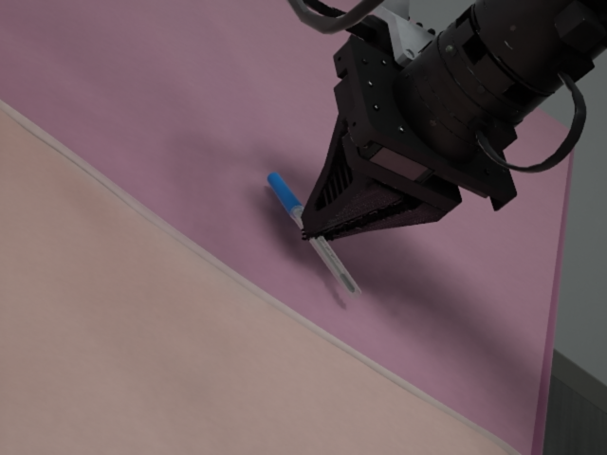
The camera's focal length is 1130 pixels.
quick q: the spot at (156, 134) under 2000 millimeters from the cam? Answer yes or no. Yes.
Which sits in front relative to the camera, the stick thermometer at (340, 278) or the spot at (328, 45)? Pretty sure it's the stick thermometer at (340, 278).
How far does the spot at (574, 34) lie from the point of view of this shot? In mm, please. Depth: 479 millimeters.
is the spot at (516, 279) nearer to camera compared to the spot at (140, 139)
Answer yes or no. No.
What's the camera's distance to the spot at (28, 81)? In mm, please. About 594 millimeters from the camera.
